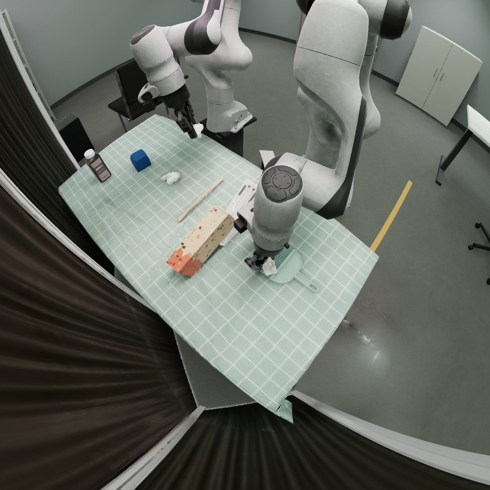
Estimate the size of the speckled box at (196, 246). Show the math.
Real span ≈ 20.5 cm
Endpoints: (176, 271), (226, 212)
Span in the image = √((226 - 176)² + (271 - 212)²) = 77 px
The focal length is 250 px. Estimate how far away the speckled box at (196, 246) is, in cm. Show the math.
Distance = focal length · real span / span in the image = 250 · 20.5 / 77 = 66.6 cm
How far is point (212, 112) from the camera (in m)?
0.927
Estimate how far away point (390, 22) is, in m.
0.237
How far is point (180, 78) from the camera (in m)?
0.500
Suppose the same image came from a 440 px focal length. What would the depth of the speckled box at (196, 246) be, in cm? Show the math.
Distance = focal length · real span / span in the image = 440 · 20.5 / 77 = 117.1 cm
